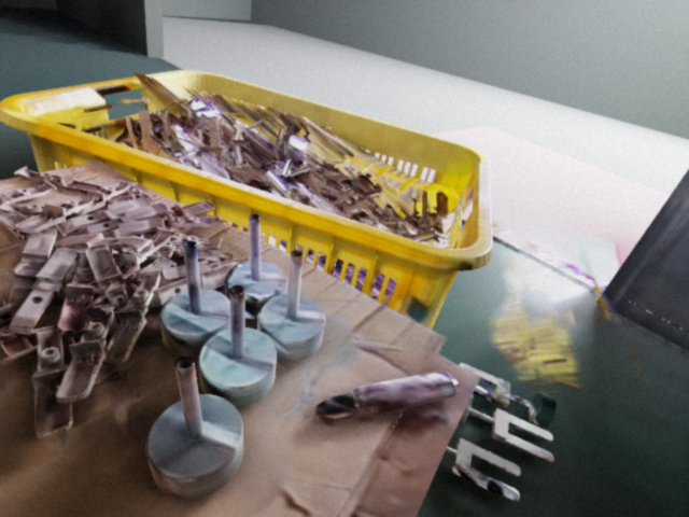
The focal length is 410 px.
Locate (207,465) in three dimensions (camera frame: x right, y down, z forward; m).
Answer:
(-0.084, 0.127, 0.250)

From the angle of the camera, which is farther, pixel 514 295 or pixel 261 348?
pixel 514 295

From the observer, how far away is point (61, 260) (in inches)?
15.03

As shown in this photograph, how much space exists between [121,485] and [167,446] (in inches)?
1.61

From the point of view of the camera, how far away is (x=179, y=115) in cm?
102.7

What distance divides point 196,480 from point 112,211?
34.2 centimetres

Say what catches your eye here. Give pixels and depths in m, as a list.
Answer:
- clip (32, 306): 0.340 m
- metal fitting (469, 448): 0.669 m
- disc fitting (276, 320): 0.356 m
- elongated cylinder (389, 392): 0.334 m

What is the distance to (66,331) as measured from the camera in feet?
1.061

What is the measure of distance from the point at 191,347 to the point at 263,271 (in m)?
0.102

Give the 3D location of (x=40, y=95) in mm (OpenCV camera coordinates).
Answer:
(-527, -282, 705)

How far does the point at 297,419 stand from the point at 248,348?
0.222 ft

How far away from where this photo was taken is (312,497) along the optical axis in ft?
0.885

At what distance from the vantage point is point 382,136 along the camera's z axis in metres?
1.026

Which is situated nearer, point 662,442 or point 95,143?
point 95,143

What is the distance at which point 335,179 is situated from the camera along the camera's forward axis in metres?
0.923

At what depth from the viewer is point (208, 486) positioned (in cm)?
25.4

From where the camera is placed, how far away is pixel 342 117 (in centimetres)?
103.5

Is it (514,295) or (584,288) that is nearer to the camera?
(514,295)
